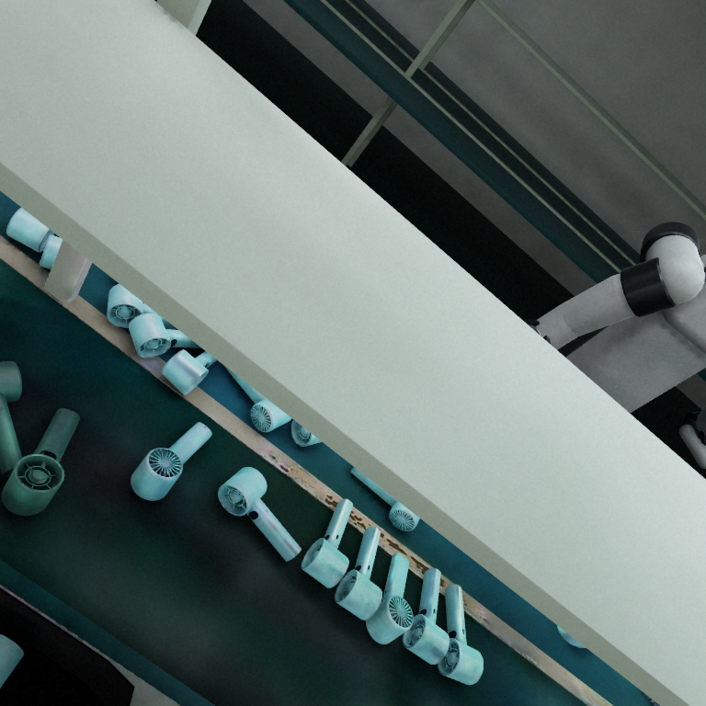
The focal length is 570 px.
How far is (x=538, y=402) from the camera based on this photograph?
0.583m

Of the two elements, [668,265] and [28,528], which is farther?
[668,265]

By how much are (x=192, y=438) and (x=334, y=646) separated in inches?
14.41

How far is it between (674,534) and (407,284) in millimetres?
376

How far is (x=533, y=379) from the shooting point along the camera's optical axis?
60.8 centimetres

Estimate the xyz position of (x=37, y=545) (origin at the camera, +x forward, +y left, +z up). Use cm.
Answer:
(67.7, 37.5, -22.9)

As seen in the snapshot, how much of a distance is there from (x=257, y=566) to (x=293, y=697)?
17.3 cm

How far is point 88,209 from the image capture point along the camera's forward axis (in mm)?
372

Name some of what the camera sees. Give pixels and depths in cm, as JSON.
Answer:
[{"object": "handheld fan", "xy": [357, 585], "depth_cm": 84.3}, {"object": "light blue fan", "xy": [153, 336], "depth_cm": 89.4}, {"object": "beige worn rail", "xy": [92, 313], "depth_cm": 91.9}]

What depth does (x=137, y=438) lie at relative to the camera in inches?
32.91

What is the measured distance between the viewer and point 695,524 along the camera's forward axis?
63.0 centimetres

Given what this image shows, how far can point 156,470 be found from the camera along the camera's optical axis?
760 mm

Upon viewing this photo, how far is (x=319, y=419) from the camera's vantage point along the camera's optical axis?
38.7 cm

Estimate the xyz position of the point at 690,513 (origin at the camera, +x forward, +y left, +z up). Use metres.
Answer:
(0.640, -0.379, -0.180)

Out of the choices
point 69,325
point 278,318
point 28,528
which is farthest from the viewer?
point 69,325

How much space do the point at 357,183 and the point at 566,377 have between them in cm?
32.8

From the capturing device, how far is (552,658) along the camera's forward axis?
1068mm
